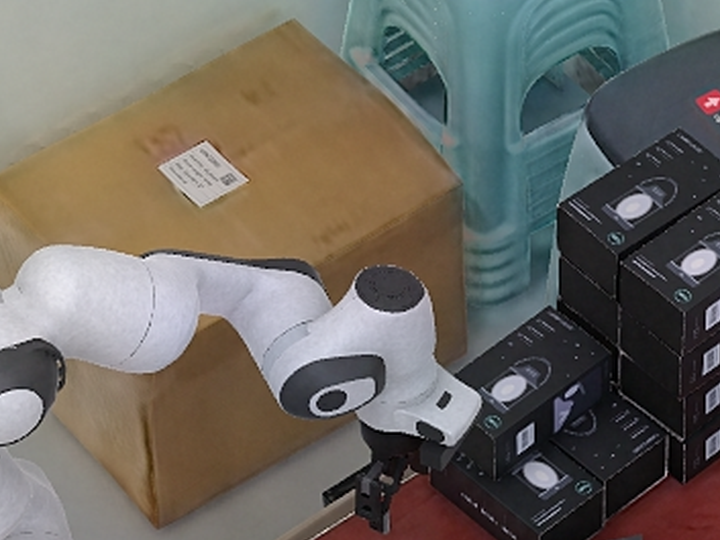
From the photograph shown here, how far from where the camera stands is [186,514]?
18.350ft

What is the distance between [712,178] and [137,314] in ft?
2.882

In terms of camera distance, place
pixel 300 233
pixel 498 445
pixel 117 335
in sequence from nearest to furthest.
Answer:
pixel 117 335 → pixel 498 445 → pixel 300 233

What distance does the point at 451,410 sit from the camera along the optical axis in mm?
4131

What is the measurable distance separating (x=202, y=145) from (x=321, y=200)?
196 millimetres

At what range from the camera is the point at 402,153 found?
18.119 feet

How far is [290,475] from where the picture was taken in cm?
563.8

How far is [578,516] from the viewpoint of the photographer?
448.6 centimetres

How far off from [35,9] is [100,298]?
1.695 m

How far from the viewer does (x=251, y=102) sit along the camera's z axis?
5599mm

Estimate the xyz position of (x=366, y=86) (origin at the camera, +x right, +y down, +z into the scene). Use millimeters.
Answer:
(8, -253, 5600)

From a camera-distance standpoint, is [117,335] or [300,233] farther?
[300,233]

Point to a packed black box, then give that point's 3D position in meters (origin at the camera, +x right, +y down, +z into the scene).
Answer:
(517, 508), at (0.173, 0.263, 4.472)

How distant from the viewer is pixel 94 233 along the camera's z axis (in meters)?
5.459

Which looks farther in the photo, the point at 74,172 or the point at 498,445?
the point at 74,172

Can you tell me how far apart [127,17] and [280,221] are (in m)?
0.387

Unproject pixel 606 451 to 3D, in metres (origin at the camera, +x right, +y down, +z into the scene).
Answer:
(0.275, 0.202, 4.522)

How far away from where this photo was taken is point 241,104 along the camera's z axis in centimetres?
559.9

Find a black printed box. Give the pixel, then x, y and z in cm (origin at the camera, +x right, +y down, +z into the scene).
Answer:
[561, 373], at (22.4, 11.5, 450.1)
